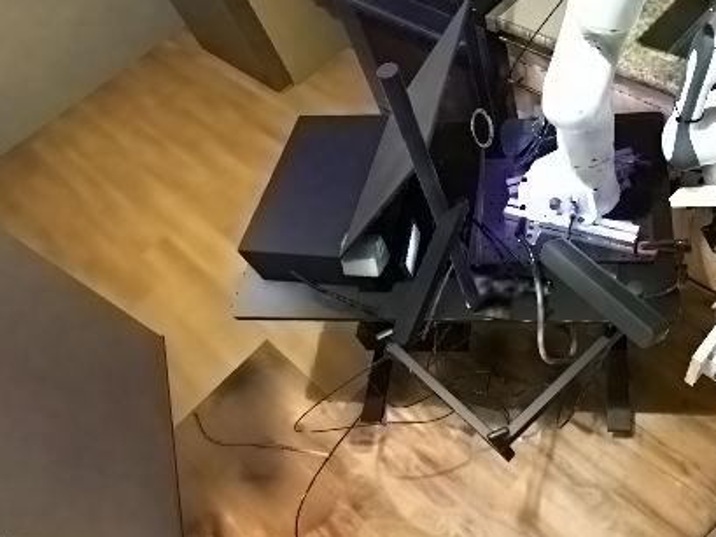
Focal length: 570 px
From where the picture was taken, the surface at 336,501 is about 1.85 metres away.
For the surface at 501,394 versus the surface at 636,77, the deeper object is the surface at 501,394.
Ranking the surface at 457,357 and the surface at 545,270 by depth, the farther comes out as the surface at 457,357.
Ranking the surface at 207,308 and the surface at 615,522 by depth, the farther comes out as the surface at 207,308.
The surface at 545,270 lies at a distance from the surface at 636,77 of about 0.53 metres.
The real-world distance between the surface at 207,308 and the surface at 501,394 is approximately 1.26 metres.
